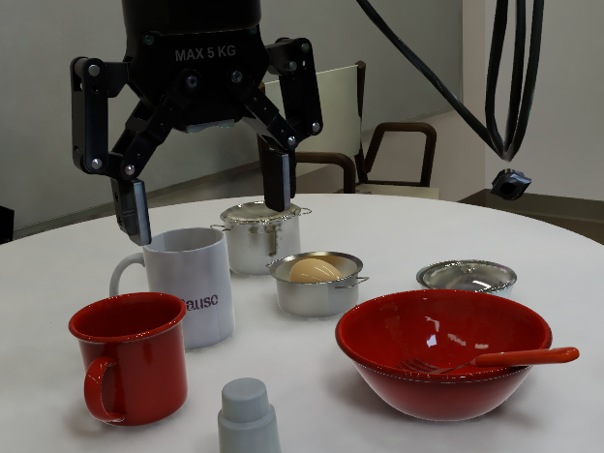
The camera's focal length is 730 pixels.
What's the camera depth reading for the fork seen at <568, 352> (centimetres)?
44.4
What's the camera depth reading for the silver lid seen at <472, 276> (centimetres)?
72.4
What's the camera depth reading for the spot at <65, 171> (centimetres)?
187.5
